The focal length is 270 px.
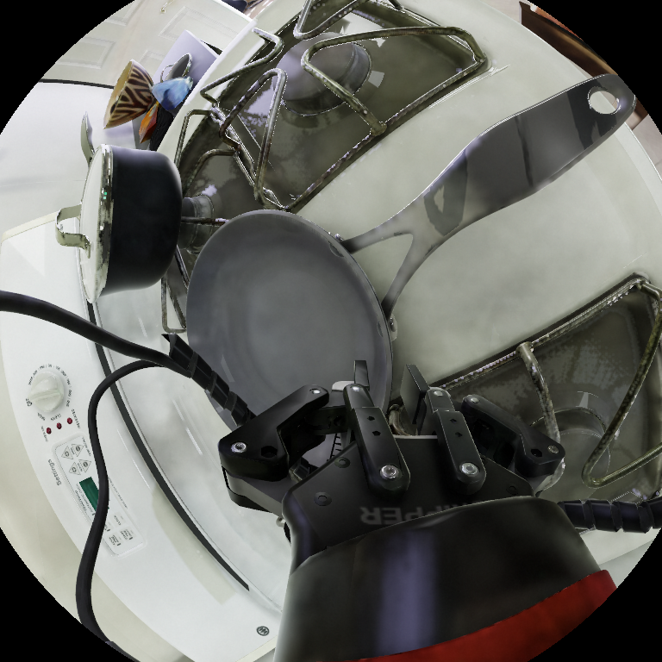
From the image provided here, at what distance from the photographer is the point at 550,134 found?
2.05 inches

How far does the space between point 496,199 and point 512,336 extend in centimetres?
10.1

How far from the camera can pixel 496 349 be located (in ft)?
0.485

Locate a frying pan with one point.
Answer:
(294, 284)

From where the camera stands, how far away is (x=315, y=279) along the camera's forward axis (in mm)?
200

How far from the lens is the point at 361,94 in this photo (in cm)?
16.0

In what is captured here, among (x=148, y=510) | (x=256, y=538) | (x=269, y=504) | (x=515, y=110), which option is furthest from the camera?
(x=256, y=538)

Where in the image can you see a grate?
(533, 372)

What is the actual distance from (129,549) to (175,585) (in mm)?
71

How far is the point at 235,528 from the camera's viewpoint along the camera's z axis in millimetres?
307

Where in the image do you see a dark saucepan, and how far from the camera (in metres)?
(131,240), 0.178 metres

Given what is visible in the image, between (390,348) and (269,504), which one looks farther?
(390,348)

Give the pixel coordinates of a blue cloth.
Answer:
(169,97)

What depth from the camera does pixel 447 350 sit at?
164 mm

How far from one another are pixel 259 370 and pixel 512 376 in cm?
22.6

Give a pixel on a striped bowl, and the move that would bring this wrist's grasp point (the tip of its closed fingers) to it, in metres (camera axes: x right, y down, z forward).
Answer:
(134, 105), offset (-0.754, -0.858, 0.356)

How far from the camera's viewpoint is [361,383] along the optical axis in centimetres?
13.3

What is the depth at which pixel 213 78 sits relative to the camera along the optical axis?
20.6 cm

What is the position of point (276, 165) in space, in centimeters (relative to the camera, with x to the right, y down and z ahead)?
(-5.4, -16.5, 22.5)

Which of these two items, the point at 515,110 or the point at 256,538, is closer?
the point at 515,110

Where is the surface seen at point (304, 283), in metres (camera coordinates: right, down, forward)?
(-0.021, -0.038, 0.206)

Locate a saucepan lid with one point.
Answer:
(93, 262)

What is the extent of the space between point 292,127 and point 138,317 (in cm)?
35.9
